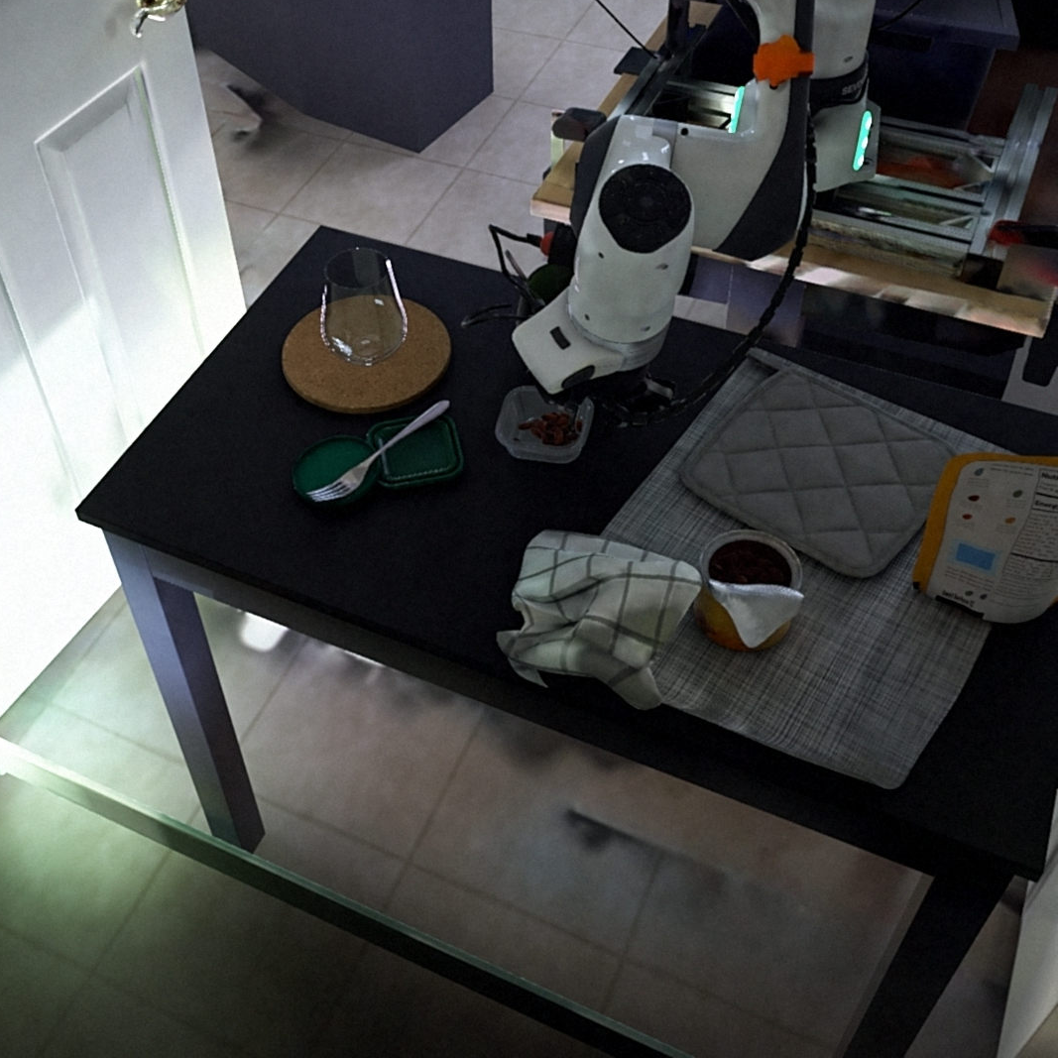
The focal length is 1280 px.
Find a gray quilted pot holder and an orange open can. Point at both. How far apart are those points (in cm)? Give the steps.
Gray quilted pot holder: pixel (762, 469), depth ≈ 122.9 cm
Orange open can: pixel (751, 613), depth ≈ 104.9 cm
Offset in the image plane ≈ 12.5 cm
Depth offset = 122.9 - 104.9 = 18.0 cm
Straight-line distance = √(offset in the image plane² + depth offset²) = √(12.5² + 18.0²) = 21.9 cm
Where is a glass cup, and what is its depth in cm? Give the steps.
Location: (359, 283)
Edges: (363, 248), (363, 365)
Span in the image = 365 - 248 = 117 px
True span ≈ 12.2 cm
Depth = focal length × true span / span in the image = 1280 × 12.2 / 117 = 133.5 cm
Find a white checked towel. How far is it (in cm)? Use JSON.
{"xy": [603, 615], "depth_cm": 105.9}
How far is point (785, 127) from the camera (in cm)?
100.0
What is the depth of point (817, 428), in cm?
126.3
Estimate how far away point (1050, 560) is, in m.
1.041
